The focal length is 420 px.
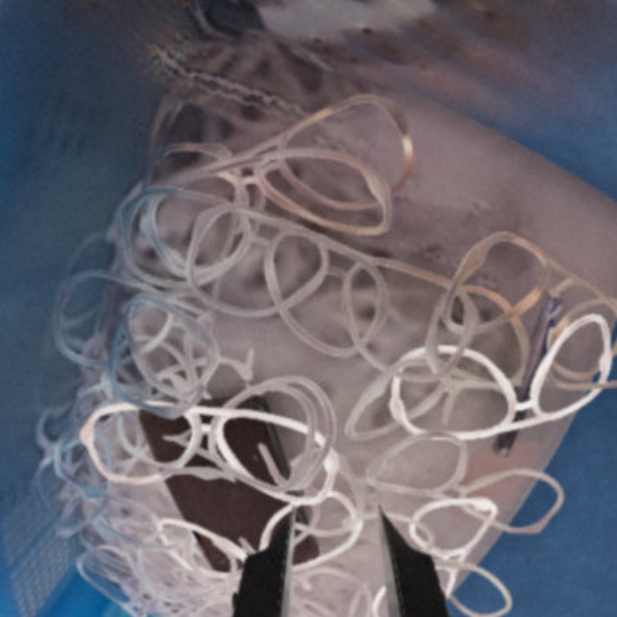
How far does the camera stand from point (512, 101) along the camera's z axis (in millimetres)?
191

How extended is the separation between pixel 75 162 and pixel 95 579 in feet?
1.35

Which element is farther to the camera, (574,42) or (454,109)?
(454,109)

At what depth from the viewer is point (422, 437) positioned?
0.20 metres

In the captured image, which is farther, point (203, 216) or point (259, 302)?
point (259, 302)

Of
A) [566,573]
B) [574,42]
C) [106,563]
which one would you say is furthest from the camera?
[106,563]

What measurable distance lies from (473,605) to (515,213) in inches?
13.34

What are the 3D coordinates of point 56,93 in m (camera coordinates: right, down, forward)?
(-0.111, -0.090, 0.143)

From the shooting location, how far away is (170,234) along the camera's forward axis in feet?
0.78

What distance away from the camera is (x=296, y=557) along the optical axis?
23.8 centimetres

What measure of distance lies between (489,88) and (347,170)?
92 millimetres

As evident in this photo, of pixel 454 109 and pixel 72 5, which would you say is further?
pixel 454 109

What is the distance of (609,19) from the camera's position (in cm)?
8.9

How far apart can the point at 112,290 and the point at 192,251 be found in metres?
0.13

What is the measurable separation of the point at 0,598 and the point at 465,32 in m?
0.46

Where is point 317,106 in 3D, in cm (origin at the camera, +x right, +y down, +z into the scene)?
(0.4, -11.5, 22.2)

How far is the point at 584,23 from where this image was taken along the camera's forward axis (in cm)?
9.8

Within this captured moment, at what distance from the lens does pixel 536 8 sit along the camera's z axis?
10.5 cm

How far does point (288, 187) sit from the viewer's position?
22.3cm

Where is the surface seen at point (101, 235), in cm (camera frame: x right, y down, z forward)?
(-13.0, -4.3, 23.9)

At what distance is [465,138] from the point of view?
22.5 centimetres

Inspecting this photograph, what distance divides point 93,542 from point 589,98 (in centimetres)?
48.3

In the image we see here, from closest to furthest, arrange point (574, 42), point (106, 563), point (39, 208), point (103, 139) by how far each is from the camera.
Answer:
point (574, 42)
point (39, 208)
point (103, 139)
point (106, 563)
